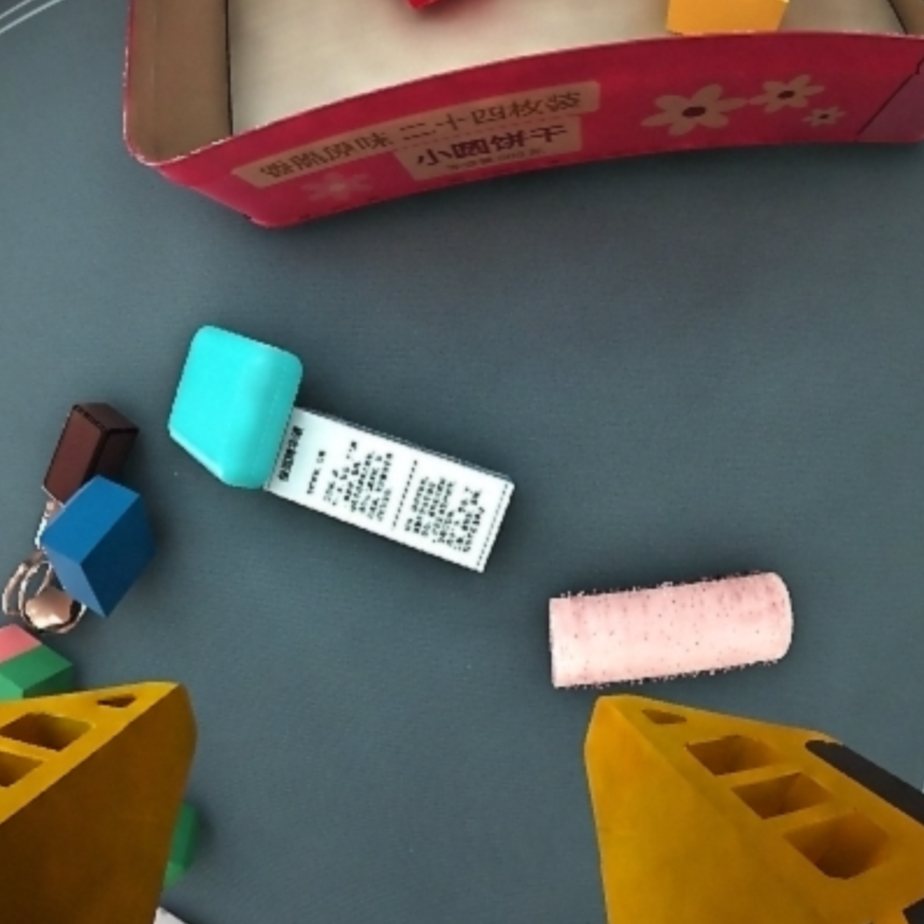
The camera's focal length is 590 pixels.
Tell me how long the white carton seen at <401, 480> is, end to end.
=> 0.064 m
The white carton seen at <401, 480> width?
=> 0.027 m
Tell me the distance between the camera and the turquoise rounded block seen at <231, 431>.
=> 0.153 m
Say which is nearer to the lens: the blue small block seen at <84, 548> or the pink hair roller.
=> the pink hair roller
